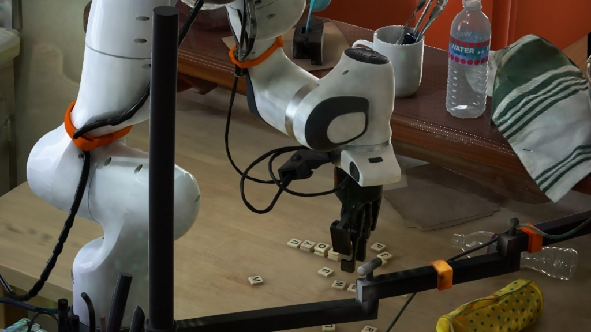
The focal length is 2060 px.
Between the water bottle at (471, 101) and the spot at (303, 323), the greater distance from the camera belongs to the water bottle at (471, 101).
From the water bottle at (471, 101) to the spot at (138, 214) it is 0.82 metres.
From where the picture was taken, the spot at (138, 214) is about 2.68 metres away.
The depth at the spot at (103, 278) is 2.76 metres.
